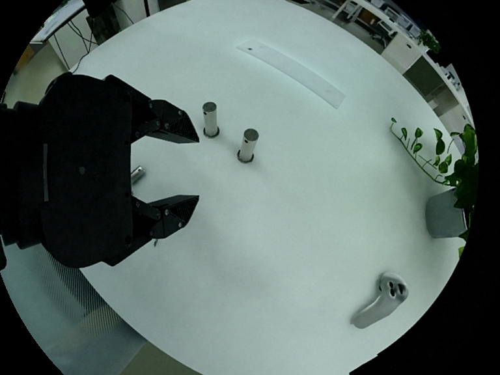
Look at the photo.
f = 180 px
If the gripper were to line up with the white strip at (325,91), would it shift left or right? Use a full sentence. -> Relative to my fingers, the white strip at (325,91) is on my right.
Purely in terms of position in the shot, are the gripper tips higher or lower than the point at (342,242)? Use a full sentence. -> The gripper tips are higher in the shot.
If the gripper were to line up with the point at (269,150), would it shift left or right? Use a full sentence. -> Relative to my fingers, the point at (269,150) is on my right.
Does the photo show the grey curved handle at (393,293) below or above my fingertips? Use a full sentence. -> In the photo, the grey curved handle at (393,293) is below the fingertips.
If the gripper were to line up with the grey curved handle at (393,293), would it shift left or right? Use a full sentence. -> Relative to my fingers, the grey curved handle at (393,293) is on my right.
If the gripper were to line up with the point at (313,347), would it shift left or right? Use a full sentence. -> Relative to my fingers, the point at (313,347) is on my right.
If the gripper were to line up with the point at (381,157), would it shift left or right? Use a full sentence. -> Relative to my fingers, the point at (381,157) is on my right.
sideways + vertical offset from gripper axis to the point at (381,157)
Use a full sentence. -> Aligning the claw with the point at (381,157) in the gripper frame takes 34.3 cm right and 4.1 cm up.
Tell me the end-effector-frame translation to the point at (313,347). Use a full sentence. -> In the end effector's own frame, reaching the point at (313,347) takes a move of 17.5 cm right, 29.1 cm down and 1.3 cm forward.
